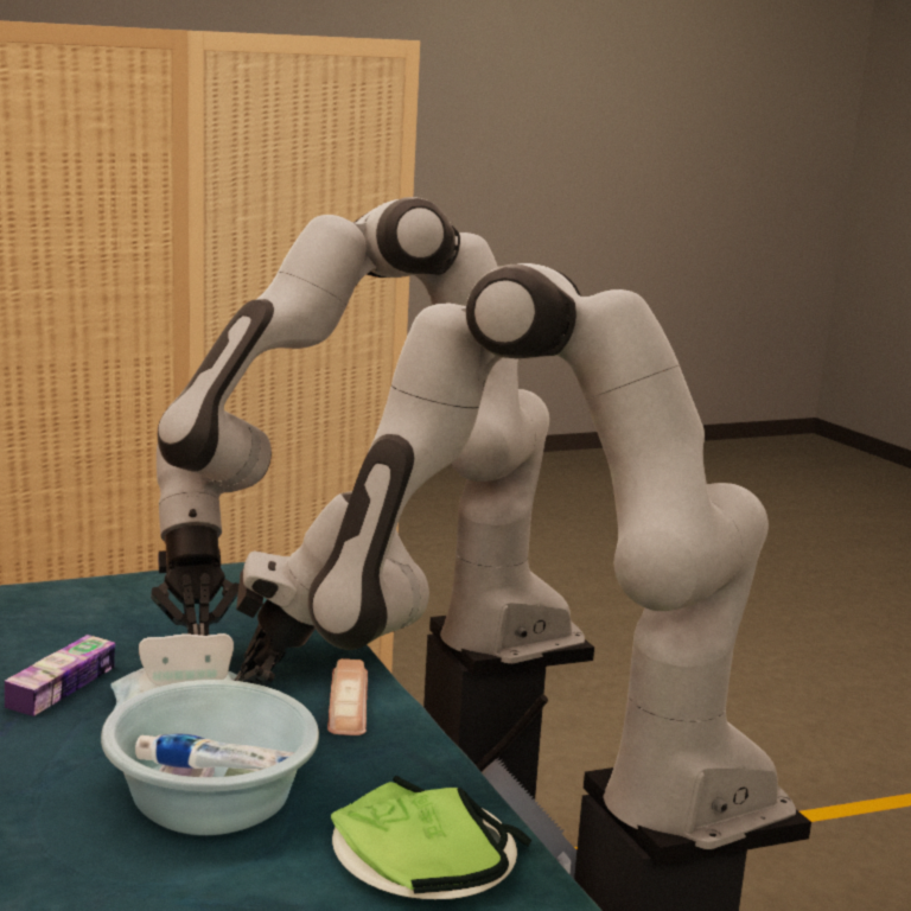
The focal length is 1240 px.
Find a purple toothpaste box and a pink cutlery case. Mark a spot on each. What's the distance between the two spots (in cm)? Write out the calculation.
Purple toothpaste box: pixel (45, 690), depth ~ 170.1 cm
Pink cutlery case: pixel (354, 670), depth ~ 180.3 cm
Offset across the image ~ 42.9 cm
Depth offset = 180.3 - 170.1 = 10.2 cm
Total distance = sqrt(offset across the image**2 + depth offset**2) = sqrt(42.9**2 + 10.2**2) = 44.1 cm
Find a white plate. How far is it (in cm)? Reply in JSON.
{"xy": [349, 861], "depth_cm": 135.0}
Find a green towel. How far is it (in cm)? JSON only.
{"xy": [431, 833], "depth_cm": 140.5}
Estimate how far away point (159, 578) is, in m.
2.20
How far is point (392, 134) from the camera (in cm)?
260.3
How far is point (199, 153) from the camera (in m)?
2.47
